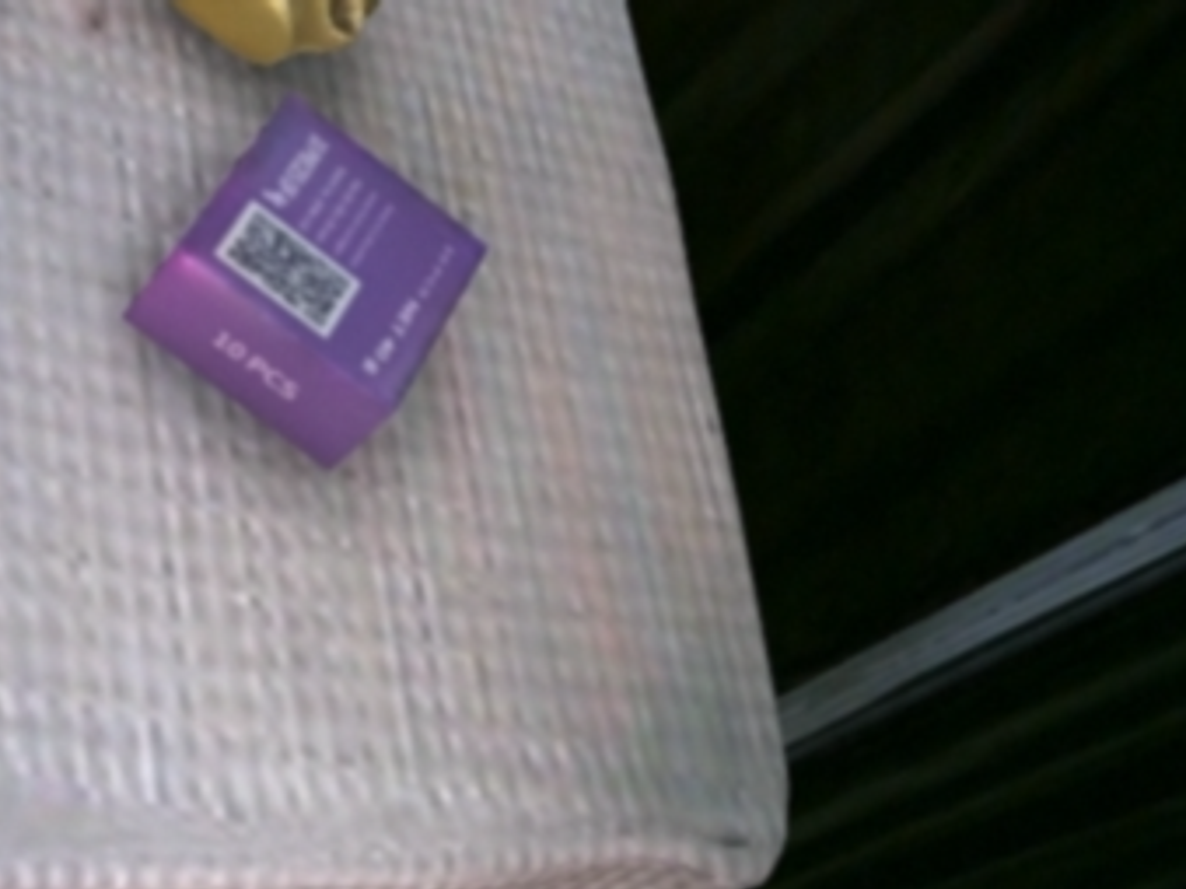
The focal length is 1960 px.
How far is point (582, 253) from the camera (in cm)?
59.1
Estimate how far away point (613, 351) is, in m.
0.581
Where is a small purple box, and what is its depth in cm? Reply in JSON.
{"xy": [309, 313], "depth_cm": 48.0}
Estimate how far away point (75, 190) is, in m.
0.505
